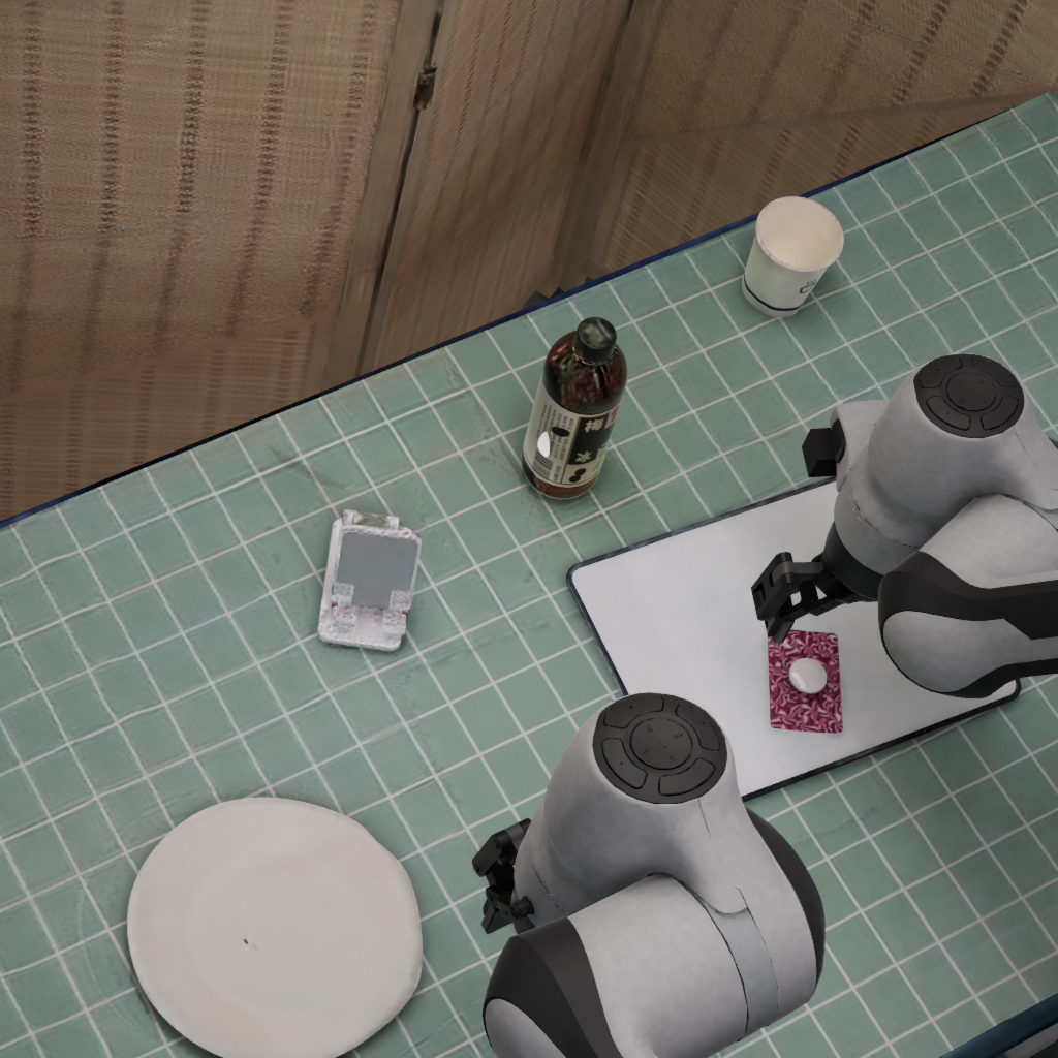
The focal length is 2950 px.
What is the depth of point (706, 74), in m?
2.88
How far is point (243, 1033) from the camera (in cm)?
202.8
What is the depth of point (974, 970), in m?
2.15
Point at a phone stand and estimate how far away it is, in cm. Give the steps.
Pixel: (373, 547)
Opposite edges: (360, 647), (379, 514)
Span in pixels = √((379 - 360)² + (647 - 514)²) = 134 px
Real span ≈ 10.6 cm
Distance = focal length × real span / span in pixels = 2950 × 10.6 / 134 = 233.4 cm
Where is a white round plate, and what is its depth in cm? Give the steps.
Pixel: (266, 883)
Opposite edges: (127, 927), (421, 927)
Span in pixels = 421 - 127 = 294 px
Real span ≈ 20.6 cm
Distance = focal length × real span / span in pixels = 2950 × 20.6 / 294 = 206.7 cm
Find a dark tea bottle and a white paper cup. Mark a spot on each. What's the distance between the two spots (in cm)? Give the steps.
Dark tea bottle: pixel (580, 403), depth ≈ 216.8 cm
White paper cup: pixel (777, 279), depth ≈ 235.4 cm
Difference in the image plane ≈ 19.3 cm
Depth difference = 235.4 - 216.8 = 18.6 cm
Total distance = √(difference in the image plane² + depth difference²) = √(19.3² + 18.6²) = 26.8 cm
